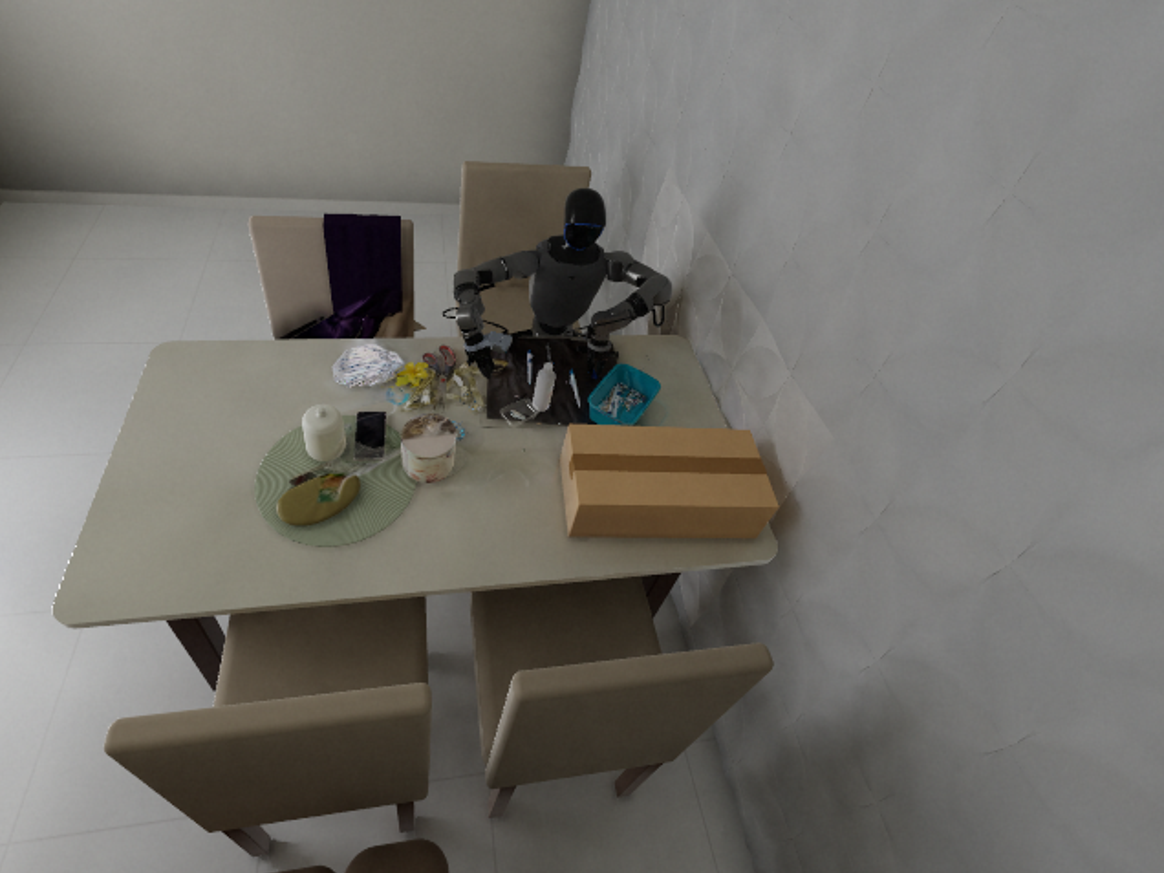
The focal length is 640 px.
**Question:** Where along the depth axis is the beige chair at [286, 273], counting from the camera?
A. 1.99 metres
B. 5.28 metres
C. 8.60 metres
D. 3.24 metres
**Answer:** A

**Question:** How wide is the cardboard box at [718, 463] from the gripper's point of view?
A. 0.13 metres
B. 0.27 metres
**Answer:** B

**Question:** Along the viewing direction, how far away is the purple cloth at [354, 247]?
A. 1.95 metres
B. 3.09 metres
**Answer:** A

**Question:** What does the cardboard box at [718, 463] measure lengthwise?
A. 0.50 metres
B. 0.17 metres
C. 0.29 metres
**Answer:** A

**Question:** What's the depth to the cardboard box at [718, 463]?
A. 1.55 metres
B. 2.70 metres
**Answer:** A

